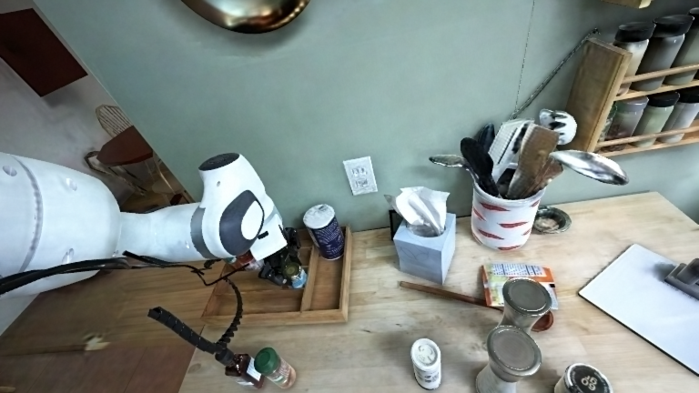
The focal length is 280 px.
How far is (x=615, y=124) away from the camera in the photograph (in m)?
0.548

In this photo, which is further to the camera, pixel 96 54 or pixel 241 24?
pixel 96 54

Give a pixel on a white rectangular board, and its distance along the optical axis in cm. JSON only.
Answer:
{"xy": [640, 268], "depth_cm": 58.2}

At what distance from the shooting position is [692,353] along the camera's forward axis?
0.467 m

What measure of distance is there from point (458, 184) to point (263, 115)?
50.6cm

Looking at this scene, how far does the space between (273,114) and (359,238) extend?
42.2 cm

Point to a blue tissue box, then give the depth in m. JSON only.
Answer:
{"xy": [435, 259], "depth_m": 0.605}

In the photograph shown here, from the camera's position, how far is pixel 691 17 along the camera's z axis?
0.424 meters

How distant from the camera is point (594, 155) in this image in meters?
0.450

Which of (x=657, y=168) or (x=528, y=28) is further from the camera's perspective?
(x=657, y=168)

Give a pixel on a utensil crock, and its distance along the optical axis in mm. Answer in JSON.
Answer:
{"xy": [511, 231], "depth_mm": 633}

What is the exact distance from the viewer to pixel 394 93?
1.869 feet

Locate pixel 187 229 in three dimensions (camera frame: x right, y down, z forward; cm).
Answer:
(-24.0, 4.9, 41.0)

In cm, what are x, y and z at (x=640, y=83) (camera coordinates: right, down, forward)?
(50.9, -19.9, 48.8)

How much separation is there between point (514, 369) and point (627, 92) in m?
0.521

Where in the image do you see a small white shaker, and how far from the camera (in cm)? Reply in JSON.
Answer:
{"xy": [423, 380], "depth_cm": 49.1}

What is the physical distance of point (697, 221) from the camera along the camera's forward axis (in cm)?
79.9

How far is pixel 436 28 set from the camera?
19.36 inches

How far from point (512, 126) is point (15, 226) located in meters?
0.675

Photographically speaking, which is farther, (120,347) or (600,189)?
(120,347)

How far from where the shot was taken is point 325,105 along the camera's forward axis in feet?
1.931
